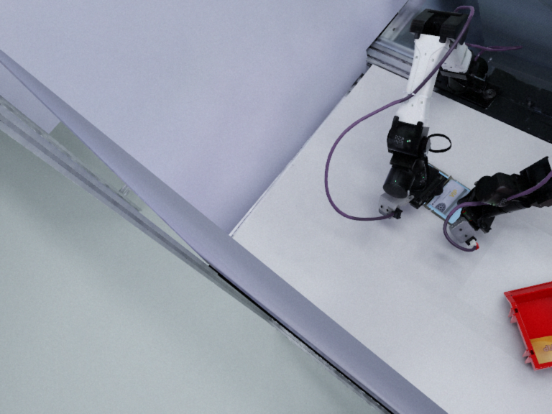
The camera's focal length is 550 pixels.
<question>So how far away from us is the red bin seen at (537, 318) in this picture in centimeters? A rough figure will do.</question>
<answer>About 121 cm</answer>
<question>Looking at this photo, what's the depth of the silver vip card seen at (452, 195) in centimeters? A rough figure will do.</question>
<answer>About 136 cm</answer>
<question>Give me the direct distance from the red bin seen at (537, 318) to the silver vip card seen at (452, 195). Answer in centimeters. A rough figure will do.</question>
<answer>About 34 cm</answer>
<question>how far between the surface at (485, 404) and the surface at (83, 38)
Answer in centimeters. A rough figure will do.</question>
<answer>About 107 cm</answer>
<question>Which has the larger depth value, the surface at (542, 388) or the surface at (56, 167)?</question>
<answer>The surface at (542, 388)</answer>
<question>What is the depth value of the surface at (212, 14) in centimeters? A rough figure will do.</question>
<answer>About 109 cm</answer>
